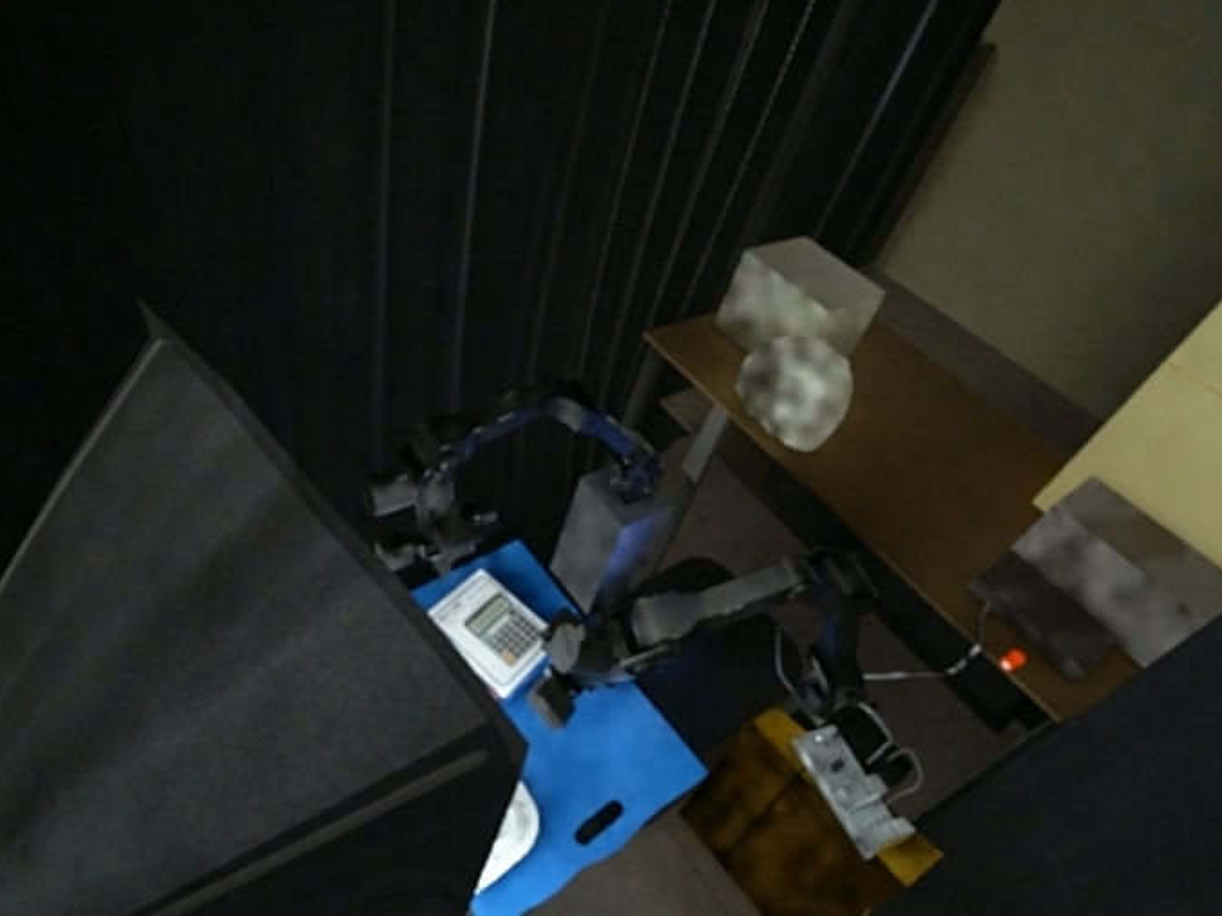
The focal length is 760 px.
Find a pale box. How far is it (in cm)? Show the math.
Location: (810, 290)
Edges: (737, 271), (857, 342)
Size in the image = √((857 − 737)² + (342 − 271)²) = 139 px
Real size ≈ 35.7 cm
Distance from the camera = focal length × real size / size in the image = 760 × 35.7 / 139 = 195.2 cm
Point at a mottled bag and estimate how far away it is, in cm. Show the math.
Location: (810, 388)
Edges: (758, 347), (836, 425)
Size in the image = √((836 − 758)² + (425 − 347)²) = 110 px
Real size ≈ 24.3 cm
Distance from the camera = focal length × real size / size in the image = 760 × 24.3 / 110 = 167.9 cm
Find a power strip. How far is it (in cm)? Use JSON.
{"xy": [833, 761], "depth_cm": 145.3}
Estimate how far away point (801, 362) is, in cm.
162.2
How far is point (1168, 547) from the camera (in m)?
1.458
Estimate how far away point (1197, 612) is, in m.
1.340
